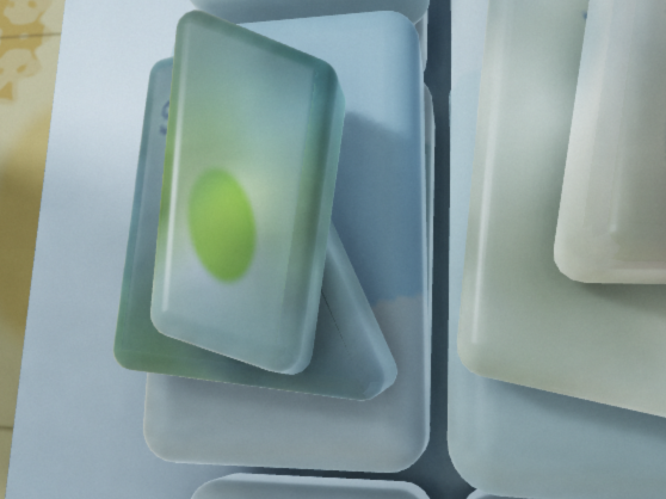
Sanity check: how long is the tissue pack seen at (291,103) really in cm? approx. 8.7 centimetres
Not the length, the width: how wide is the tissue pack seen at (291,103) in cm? approx. 4.7 centimetres
